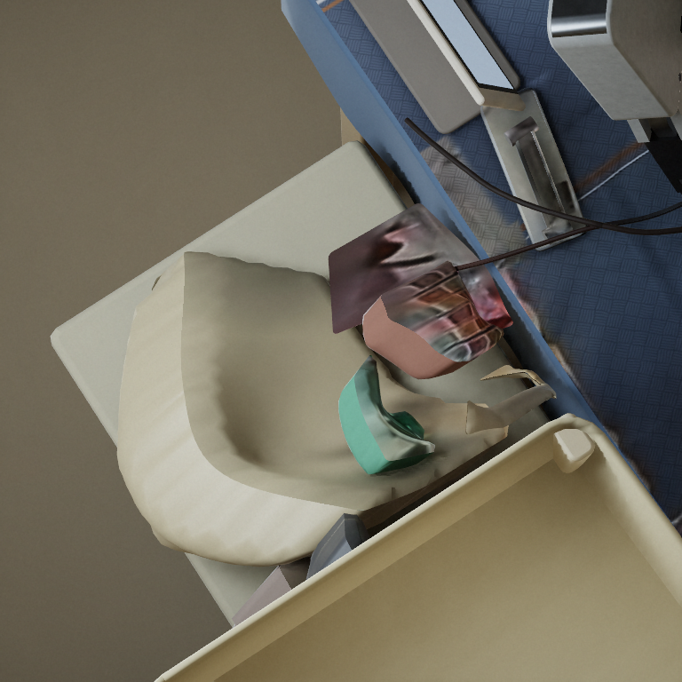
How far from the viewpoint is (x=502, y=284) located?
5.847 ft

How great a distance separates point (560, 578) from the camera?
137.8 centimetres

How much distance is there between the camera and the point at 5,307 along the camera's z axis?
2.544m

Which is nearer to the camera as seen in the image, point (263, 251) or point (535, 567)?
point (535, 567)

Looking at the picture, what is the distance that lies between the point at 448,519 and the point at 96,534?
3.886ft

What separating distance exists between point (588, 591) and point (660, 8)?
355 millimetres

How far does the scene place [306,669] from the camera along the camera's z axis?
1.372 meters

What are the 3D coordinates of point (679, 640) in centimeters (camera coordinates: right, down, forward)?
(19.1, 16.9, 137.2)

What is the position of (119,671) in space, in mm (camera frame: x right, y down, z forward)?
(-226, 337, 2483)

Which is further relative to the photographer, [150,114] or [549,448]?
[150,114]

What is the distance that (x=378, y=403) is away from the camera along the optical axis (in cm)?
173.2

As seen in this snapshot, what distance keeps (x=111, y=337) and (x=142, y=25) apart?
32.08 inches

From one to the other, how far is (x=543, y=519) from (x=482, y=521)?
0.114 ft

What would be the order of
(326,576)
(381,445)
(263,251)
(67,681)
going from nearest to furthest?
1. (326,576)
2. (381,445)
3. (263,251)
4. (67,681)

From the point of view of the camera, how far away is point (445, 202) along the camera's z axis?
5.892 ft

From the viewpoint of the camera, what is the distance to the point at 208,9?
8.507 feet

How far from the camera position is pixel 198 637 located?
2.487m
